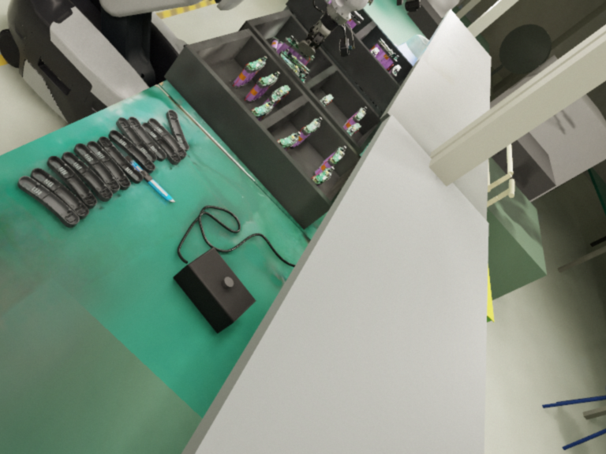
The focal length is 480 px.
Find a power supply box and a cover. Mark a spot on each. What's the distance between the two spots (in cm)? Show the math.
Power supply box: at (220, 307), depth ≈ 91.1 cm
Cover: at (113, 167), depth ≈ 99.3 cm
Offset across the image ≈ 36.2 cm
Depth offset = 99.3 - 91.1 = 8.2 cm
Distance = √(offset across the image² + depth offset²) = √(36.2² + 8.2²) = 37.1 cm
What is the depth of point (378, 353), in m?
0.579
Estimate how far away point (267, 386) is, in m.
0.444
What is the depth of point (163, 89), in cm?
125.0
